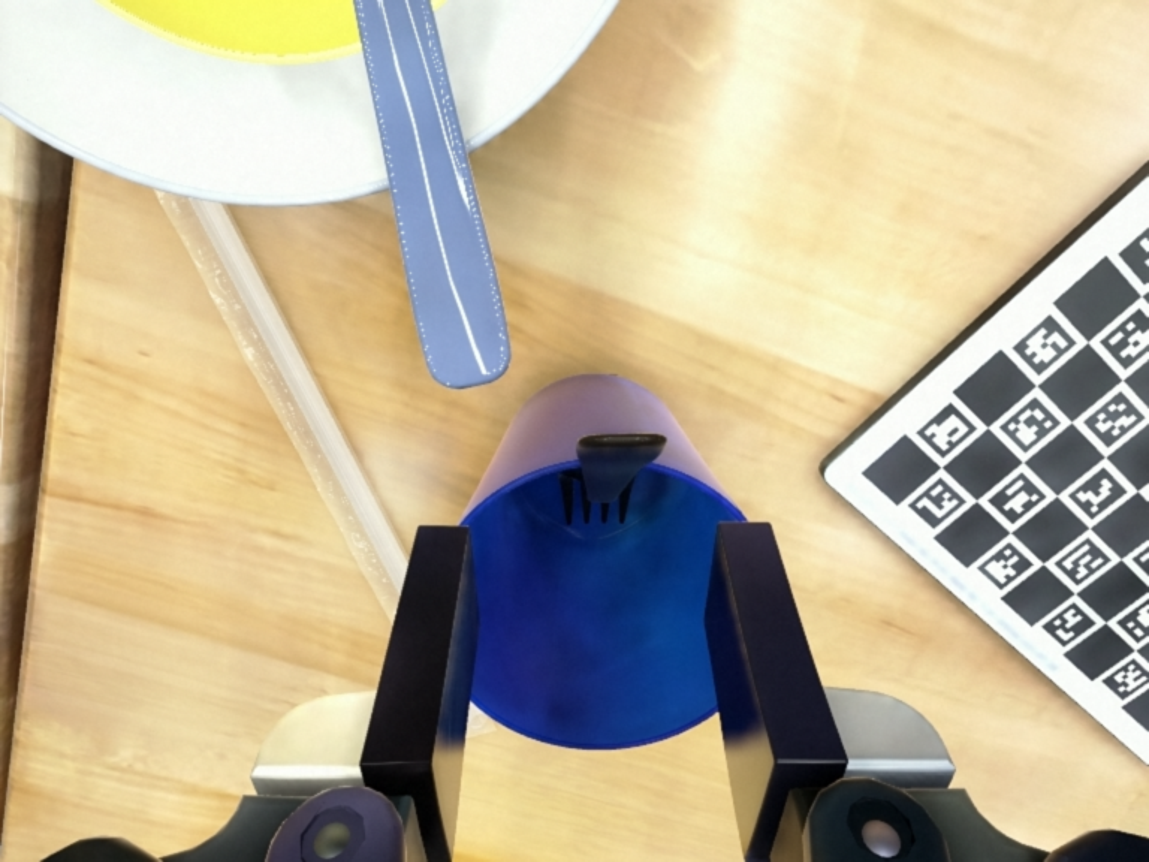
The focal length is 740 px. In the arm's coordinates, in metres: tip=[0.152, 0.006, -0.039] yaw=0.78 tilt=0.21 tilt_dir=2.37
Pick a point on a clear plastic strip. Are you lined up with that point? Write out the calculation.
Clear plastic strip: pixel (313, 422)
Where the gripper would land: (589, 470)
Gap right in the picture ≈ -0.092 m
Gap up in the picture ≈ -0.032 m, after correcting for the viewing angle (in raw pixels, the point is above the landing spot)
Picture right, in the arm's axes = (cos(yaw), sin(yaw)) = (cos(0.78), sin(0.78)) = (0.711, 0.703)
Picture up, in the arm's axes = (-sin(yaw), cos(yaw)) = (-0.703, 0.711)
Move = gap right × picture right + gap up × picture up = -0.092 × (0.711, 0.703) + (-0.032) × (-0.703, 0.711) = (-0.043, -0.087) m
Target = tip + move = (0.152, 0.006) + (-0.043, -0.087) = (0.109, -0.081) m
Distance to move = √((-0.043)² + (-0.087)²) = 0.097 m
Lined up (within 0.02 m)? 0.097 ≥ 0.02, so no
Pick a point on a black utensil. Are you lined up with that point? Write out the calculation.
Black utensil: pixel (596, 454)
Where the gripper would land: (589, 470)
Gap right in the picture ≈ 0.000 m
Gap up in the picture ≈ 0.013 m
Picture right, in the arm's axes = (cos(yaw), sin(yaw)) = (cos(0.78), sin(0.78)) = (0.711, 0.703)
Picture up, in the arm's axes = (-sin(yaw), cos(yaw)) = (-0.703, 0.711)
Move = gap right × picture right + gap up × picture up = 0.000 × (0.711, 0.703) + 0.013 × (-0.703, 0.711) = (-0.009, 0.009) m
Target = tip + move = (0.152, 0.006) + (-0.009, 0.009) = (0.143, 0.015) m
Distance to move = √((-0.009)² + 0.009²) = 0.013 m
Lined up (within 0.02 m)? 0.013 < 0.02, so yes
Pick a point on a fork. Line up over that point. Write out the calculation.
Fork: pixel (442, 214)
Where the gripper would land: (589, 470)
Gap right in the picture ≈ -0.031 m
Gap up in the picture ≈ 0.044 m
Picture right, in the arm's axes = (cos(yaw), sin(yaw)) = (cos(0.78), sin(0.78)) = (0.711, 0.703)
Picture up, in the arm's axes = (-sin(yaw), cos(yaw)) = (-0.703, 0.711)
Move = gap right × picture right + gap up × picture up = -0.031 × (0.711, 0.703) + 0.044 × (-0.703, 0.711) = (-0.053, 0.009) m
Target = tip + move = (0.152, 0.006) + (-0.053, 0.009) = (0.099, 0.015) m
Distance to move = √((-0.053)² + 0.009²) = 0.054 m
Lined up before moving (within 0.02 m)? 0.054 ≥ 0.02, so no
